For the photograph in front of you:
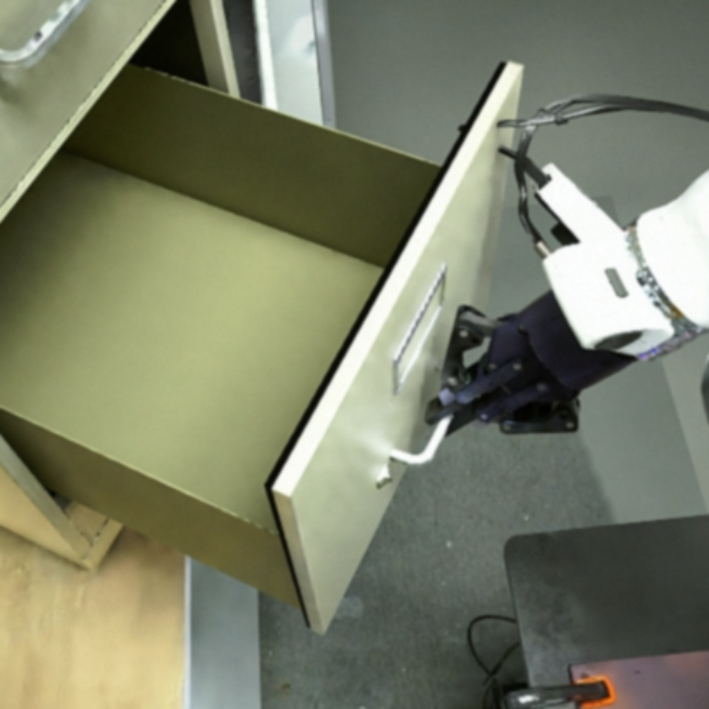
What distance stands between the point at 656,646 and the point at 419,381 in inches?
16.97

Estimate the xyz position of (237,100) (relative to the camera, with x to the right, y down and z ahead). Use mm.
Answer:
(-99, -215, 839)

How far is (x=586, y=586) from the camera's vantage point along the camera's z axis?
102.2cm

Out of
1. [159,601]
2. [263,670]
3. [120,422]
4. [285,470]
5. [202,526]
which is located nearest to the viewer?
[285,470]

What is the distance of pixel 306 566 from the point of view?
63.7 cm

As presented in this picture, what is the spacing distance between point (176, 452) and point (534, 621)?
1.352 ft

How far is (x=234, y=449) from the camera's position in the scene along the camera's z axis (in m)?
0.862

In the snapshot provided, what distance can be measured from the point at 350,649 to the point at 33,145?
1347 mm

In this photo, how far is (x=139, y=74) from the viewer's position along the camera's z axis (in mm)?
872

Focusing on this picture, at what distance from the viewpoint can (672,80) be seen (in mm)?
2444

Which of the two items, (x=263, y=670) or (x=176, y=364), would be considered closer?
(x=176, y=364)

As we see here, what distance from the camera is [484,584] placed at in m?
1.835

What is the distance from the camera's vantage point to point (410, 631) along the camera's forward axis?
1.795 m

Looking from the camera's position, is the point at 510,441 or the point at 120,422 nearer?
the point at 120,422

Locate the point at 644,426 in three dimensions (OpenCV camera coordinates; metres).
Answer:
(0.577, 0.144, 1.984)

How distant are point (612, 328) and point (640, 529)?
514 millimetres

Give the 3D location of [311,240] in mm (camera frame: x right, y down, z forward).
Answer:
(-43, -112, 969)

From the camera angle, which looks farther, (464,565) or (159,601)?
(464,565)

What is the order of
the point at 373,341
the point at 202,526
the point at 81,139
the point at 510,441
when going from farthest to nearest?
the point at 510,441 > the point at 81,139 > the point at 202,526 > the point at 373,341

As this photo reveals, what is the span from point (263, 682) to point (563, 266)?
1.347 metres

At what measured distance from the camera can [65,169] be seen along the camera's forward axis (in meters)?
1.032

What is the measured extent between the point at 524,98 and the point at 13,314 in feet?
5.787

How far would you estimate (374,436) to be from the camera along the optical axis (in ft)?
2.242
